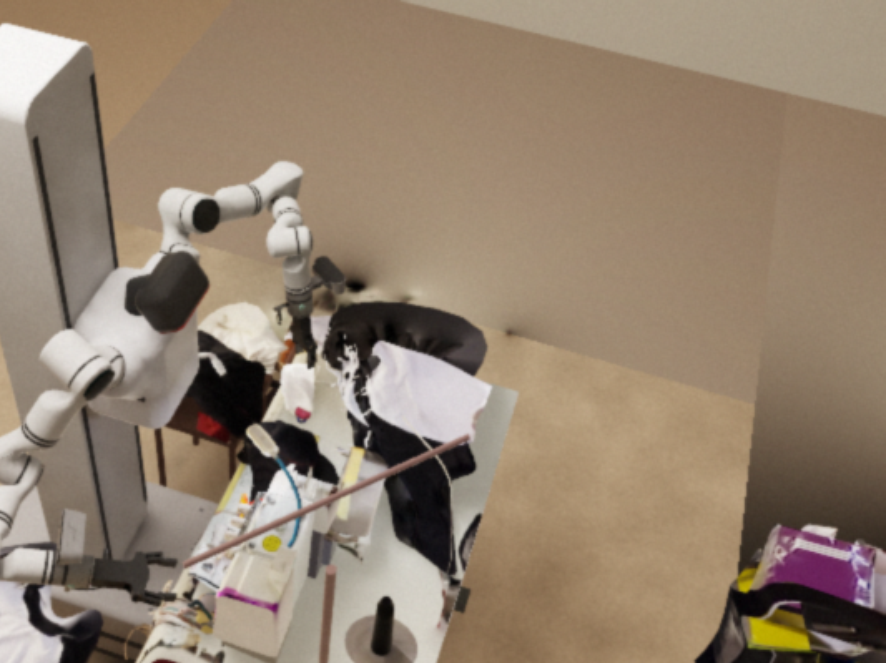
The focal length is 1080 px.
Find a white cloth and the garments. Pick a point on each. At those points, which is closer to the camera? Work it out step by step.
White cloth: at (298, 383), depth ~ 249.3 cm
Garments: at (396, 379), depth ~ 226.1 cm
Depths: 226.1 < 249.3
Closer: garments
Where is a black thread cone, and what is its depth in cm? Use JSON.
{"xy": [384, 635], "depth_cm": 186.8}
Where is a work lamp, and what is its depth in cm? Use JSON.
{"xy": [265, 446], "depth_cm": 202.1}
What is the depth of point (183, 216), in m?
2.145
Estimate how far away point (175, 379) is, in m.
2.145
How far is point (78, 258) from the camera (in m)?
1.994
